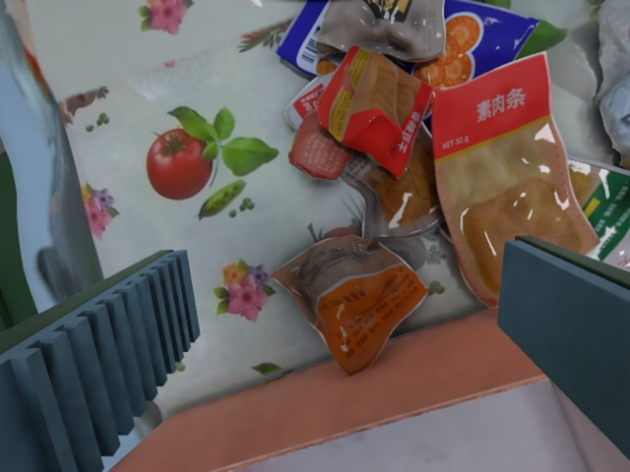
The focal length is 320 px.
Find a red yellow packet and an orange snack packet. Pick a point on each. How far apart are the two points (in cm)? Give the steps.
Red yellow packet: at (383, 103), depth ≈ 19.9 cm
Orange snack packet: at (362, 303), depth ≈ 23.1 cm
Offset in the image plane ≈ 13.3 cm
Depth offset = 23.1 - 19.9 = 3.2 cm
Distance = √(offset in the image plane² + depth offset²) = √(13.3² + 3.2²) = 13.7 cm
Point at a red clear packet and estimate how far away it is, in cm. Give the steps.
Pixel: (482, 141)
Edges: (440, 202), (567, 166)
Apparent span = √((567 - 440)² + (202 - 166)²) = 132 px
Real span ≈ 8.8 cm
Depth = focal length · real span / apparent span = 320 · 8.8 / 132 = 21.3 cm
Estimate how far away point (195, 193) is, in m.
0.290
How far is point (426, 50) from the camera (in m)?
0.218
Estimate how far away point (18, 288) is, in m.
0.611
